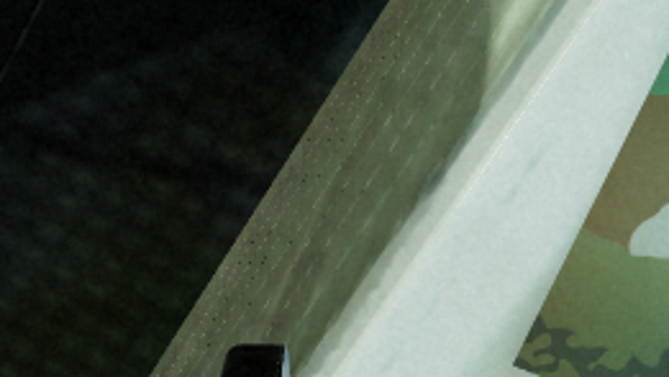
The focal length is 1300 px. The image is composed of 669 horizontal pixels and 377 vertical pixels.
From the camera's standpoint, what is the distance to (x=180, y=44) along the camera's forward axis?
3.141 ft

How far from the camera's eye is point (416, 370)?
0.36 m

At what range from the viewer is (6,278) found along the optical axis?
1.02 metres

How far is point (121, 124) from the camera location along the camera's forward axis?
0.98 metres

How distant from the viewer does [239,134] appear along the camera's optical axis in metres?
0.98

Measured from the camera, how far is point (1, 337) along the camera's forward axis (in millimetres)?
1034

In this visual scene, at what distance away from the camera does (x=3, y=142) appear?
3.232 feet

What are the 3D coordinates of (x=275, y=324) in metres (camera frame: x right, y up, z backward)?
(-0.023, -0.053, -0.503)

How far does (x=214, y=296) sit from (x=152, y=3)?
10.60 inches

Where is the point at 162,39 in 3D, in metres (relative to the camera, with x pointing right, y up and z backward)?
(-0.125, 0.108, -0.957)

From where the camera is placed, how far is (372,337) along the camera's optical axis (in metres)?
0.36

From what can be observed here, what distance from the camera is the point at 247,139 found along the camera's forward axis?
38.46 inches

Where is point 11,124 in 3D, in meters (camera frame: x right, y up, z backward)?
(-0.241, 0.048, -0.981)
